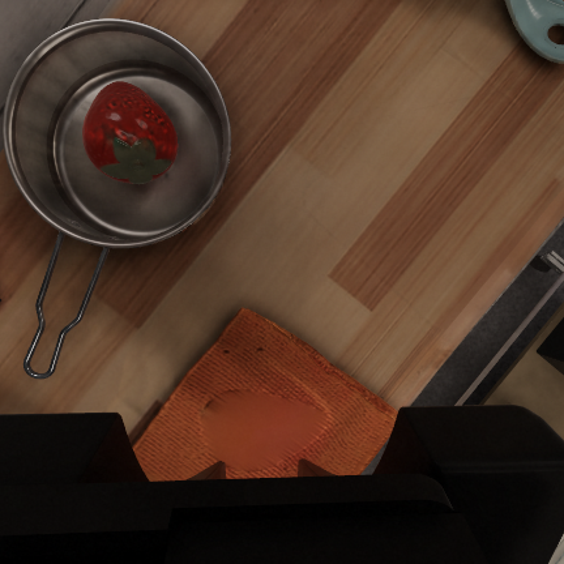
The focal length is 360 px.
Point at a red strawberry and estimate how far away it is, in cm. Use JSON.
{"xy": [128, 142], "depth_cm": 14.7}
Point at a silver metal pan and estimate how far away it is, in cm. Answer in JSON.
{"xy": [146, 218], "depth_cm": 18.5}
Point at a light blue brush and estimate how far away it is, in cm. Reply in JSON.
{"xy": [530, 20], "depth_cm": 18.5}
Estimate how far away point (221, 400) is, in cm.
18.4
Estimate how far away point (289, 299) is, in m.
0.191
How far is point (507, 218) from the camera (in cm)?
19.3
